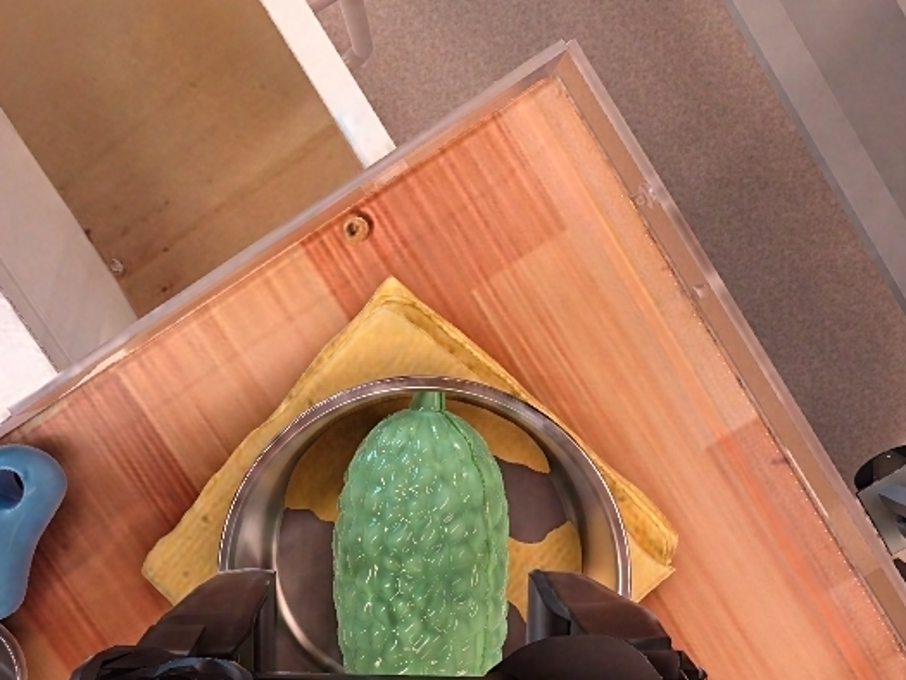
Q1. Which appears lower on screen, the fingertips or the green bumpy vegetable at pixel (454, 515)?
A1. The fingertips

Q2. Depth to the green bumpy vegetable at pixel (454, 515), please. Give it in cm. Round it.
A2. 21 cm

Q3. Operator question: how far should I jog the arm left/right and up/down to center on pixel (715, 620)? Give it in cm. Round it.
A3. Right by 9 cm and down by 2 cm

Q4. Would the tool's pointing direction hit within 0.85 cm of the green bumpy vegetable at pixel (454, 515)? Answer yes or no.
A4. No

